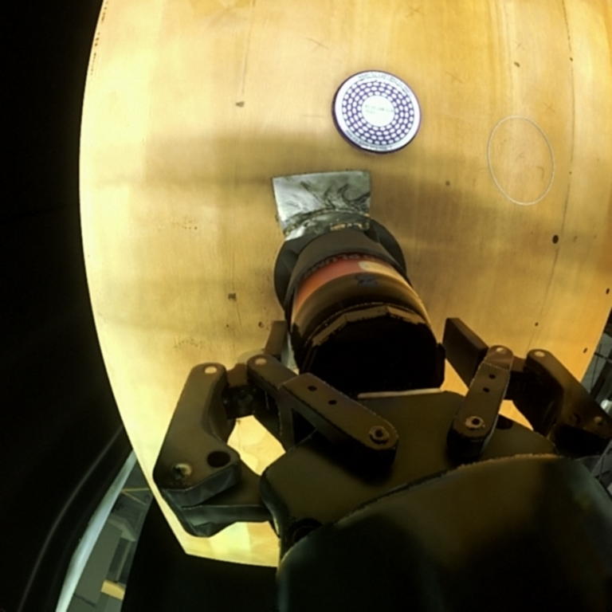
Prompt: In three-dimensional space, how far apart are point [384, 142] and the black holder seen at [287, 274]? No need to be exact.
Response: As the crow flies, point [384, 142] to the black holder seen at [287, 274] is 12cm.

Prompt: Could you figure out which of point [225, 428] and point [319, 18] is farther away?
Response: Between point [225, 428] and point [319, 18], the one lying at greater depth is point [319, 18].

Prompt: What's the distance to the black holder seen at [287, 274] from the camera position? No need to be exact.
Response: The z-distance from the camera to the black holder seen at [287, 274] is 23cm.

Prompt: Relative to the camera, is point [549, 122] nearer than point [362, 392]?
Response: no

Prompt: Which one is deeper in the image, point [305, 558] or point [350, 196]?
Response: Of point [350, 196] and point [305, 558], the one sitting further away is point [350, 196].

